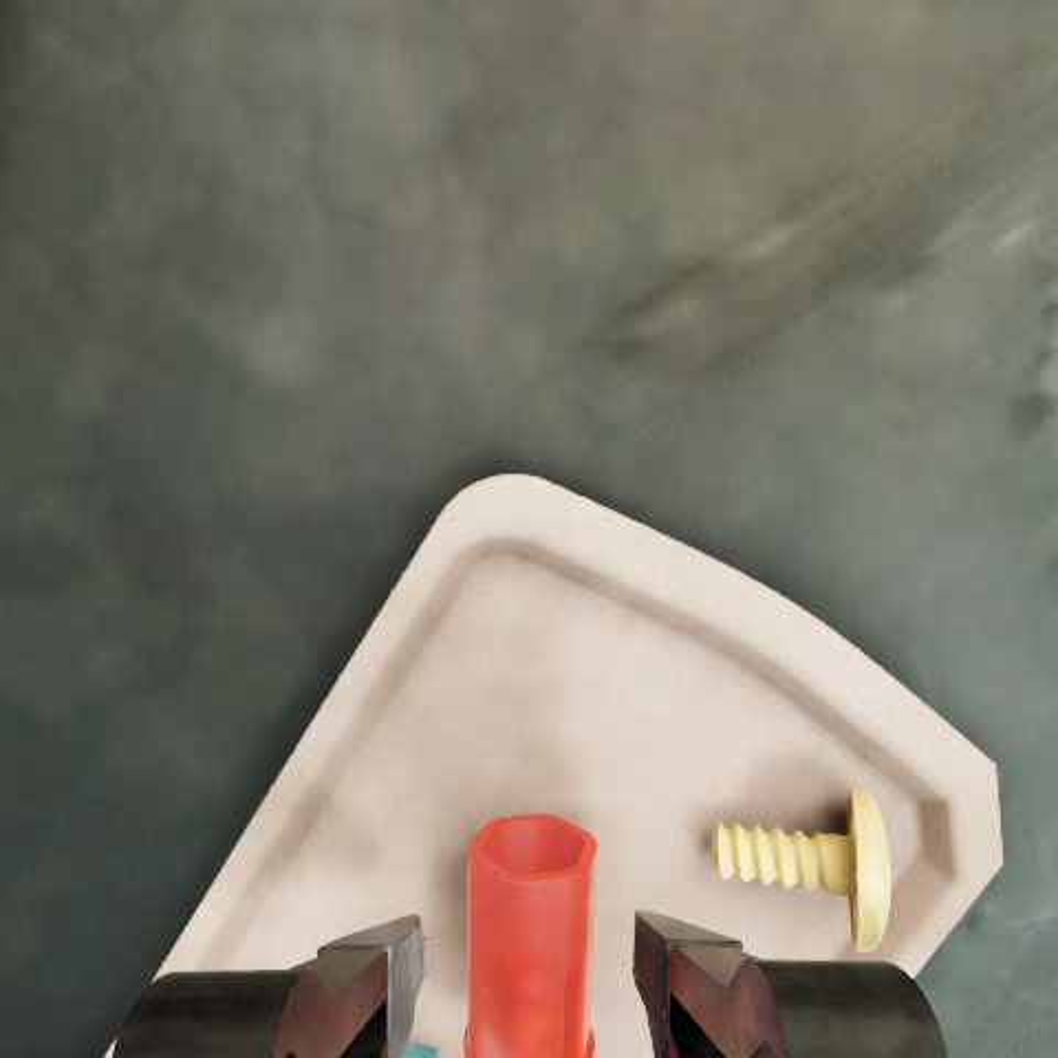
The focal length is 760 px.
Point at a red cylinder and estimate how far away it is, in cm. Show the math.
Position in the image: (543, 926)
Opposite edges: (467, 935), (592, 936)
Size in pixels = √((592 − 467)² + (936 − 935)²) = 125 px
Actual size ≈ 2.7 cm
Distance = focal length × actual size ÷ size in pixels = 760 × 2.7 ÷ 125 = 16.4 cm
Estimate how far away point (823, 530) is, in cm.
17.6
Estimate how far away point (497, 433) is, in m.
0.173
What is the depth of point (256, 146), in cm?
16.4
